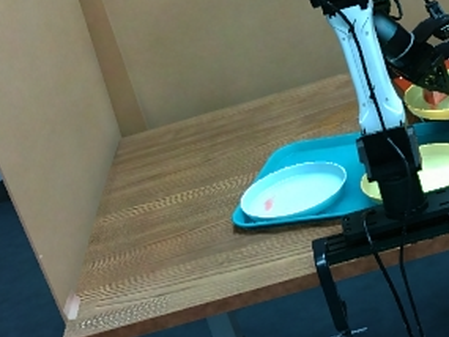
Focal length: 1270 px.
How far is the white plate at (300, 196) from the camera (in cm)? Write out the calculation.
Actual size ≈ 17.9 cm
Edge pixels: (241, 202), (344, 181)
Size in the image = √((344 - 241)² + (202 - 181)²) = 105 px
Depth = focal length · actual size / size in the image = 1270 · 17.9 / 105 = 216.5 cm
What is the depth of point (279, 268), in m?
1.938
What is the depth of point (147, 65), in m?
2.607
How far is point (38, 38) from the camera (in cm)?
226.7
